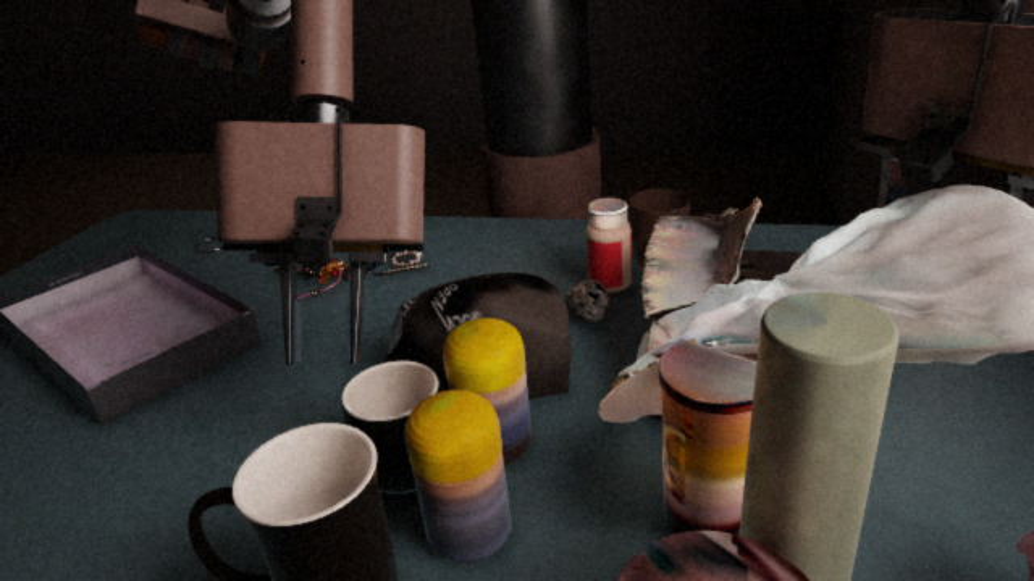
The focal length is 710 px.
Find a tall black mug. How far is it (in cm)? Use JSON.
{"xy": [311, 470], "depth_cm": 44.5}
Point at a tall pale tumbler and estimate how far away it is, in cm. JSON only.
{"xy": [815, 460], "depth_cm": 31.0}
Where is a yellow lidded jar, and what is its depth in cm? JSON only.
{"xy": [466, 512], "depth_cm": 45.1}
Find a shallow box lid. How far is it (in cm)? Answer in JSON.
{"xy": [88, 330], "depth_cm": 80.2}
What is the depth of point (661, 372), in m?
0.43
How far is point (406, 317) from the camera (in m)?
0.63
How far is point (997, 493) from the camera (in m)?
0.49
